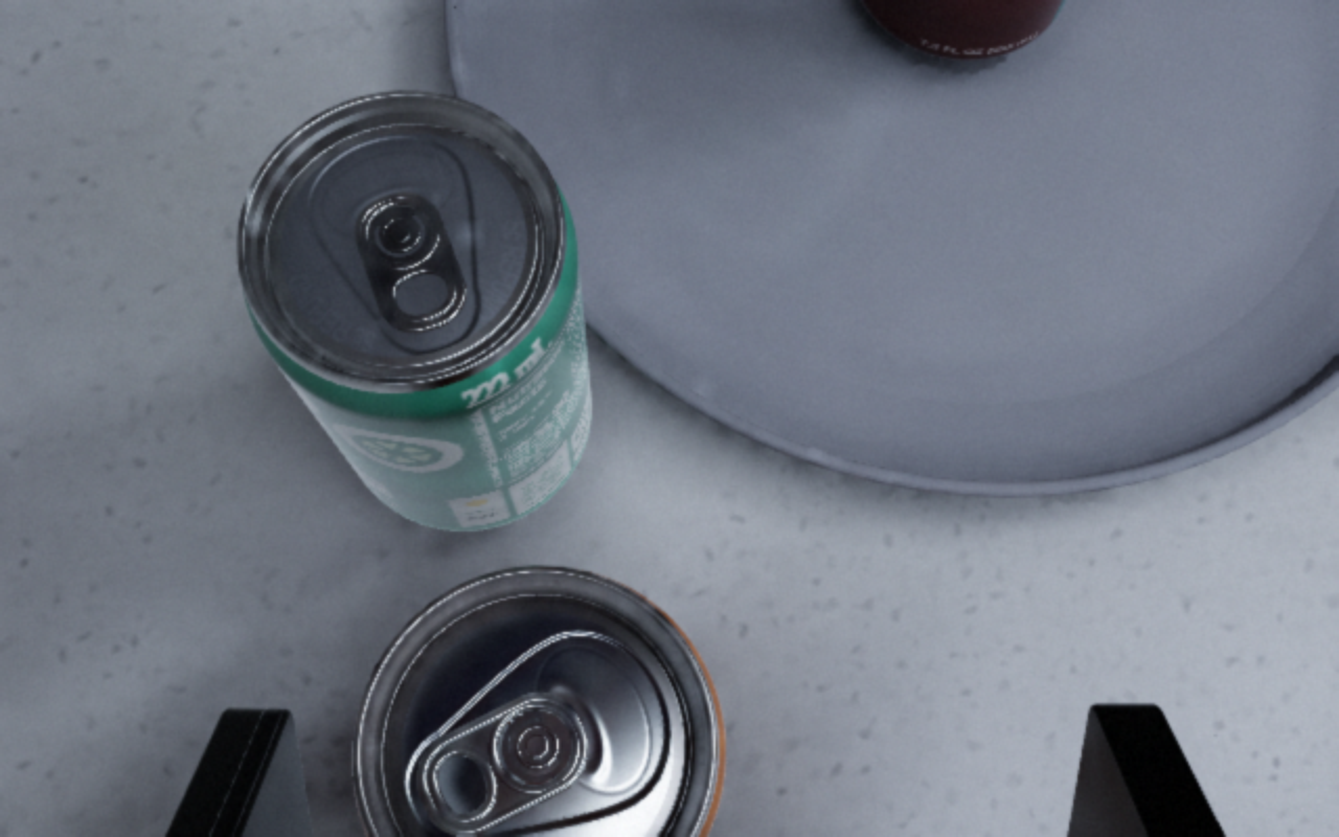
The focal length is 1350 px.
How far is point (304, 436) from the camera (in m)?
0.319
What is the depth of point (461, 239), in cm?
22.4
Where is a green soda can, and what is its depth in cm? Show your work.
Pixel: (475, 312)
Edge pixels: (303, 401), (568, 206)
Apparent size = √((568 - 303)² + (401 - 206)²) = 329 px
Physical size ≈ 5.5 cm
Distance from the camera = focal length × physical size / apparent size = 1350 × 5.5 / 329 = 22.6 cm
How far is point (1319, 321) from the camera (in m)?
0.328
